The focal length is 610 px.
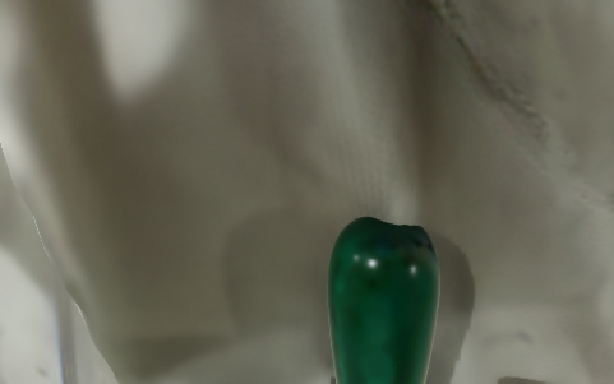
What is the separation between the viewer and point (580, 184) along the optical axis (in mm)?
118

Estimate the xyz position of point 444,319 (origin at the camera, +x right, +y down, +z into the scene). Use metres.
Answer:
(0.029, 0.027, 0.128)

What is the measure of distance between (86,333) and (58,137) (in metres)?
0.056

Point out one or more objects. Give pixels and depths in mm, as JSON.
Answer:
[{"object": "green screwdriver", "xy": [383, 346], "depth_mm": 108}]

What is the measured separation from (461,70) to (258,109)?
0.037 metres

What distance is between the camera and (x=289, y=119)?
114mm

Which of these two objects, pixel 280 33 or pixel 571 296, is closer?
pixel 280 33

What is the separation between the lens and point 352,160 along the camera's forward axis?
0.356 ft

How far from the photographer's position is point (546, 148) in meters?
0.116

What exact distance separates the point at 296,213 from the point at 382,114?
0.030 meters

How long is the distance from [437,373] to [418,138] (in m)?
0.056

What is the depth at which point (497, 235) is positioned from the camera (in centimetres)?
12.3

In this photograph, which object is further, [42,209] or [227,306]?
[227,306]

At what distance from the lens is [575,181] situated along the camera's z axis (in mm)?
118

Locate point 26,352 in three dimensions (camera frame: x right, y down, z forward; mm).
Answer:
(-66, 38, 141)

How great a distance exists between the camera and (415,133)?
0.104 metres

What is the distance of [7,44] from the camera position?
95 millimetres
